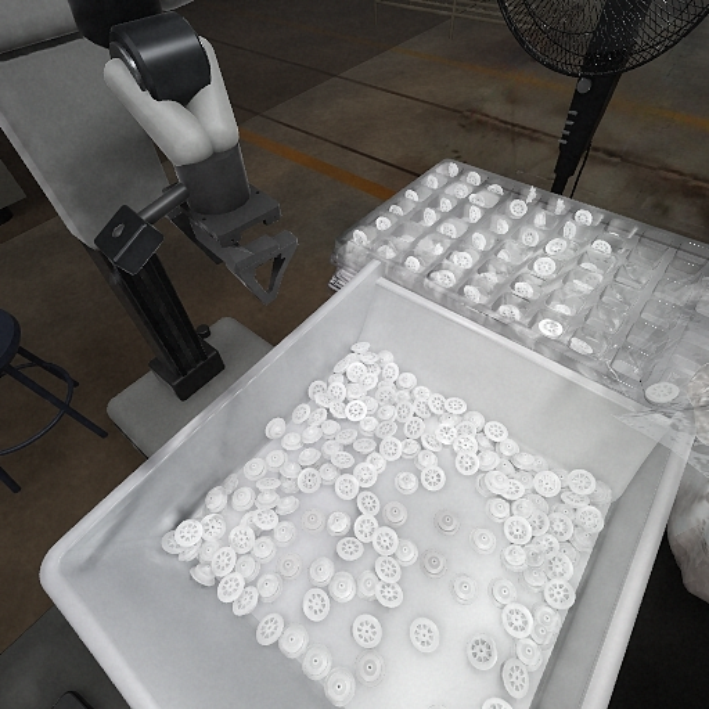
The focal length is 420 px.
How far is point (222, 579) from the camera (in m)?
0.430
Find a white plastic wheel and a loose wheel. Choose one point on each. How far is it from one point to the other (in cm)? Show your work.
White plastic wheel: at (450, 521), depth ~ 45.4 cm
Loose wheel: at (341, 582), depth ~ 42.2 cm
Difference across the image ~ 12.6 cm
Depth difference = 45.4 - 42.2 = 3.2 cm
Total distance = sqrt(difference across the image**2 + depth difference**2) = sqrt(12.6**2 + 3.2**2) = 13.0 cm
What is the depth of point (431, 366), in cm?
56.7
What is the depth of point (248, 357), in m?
1.290
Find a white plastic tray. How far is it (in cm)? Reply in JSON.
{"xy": [146, 607], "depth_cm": 36.2}
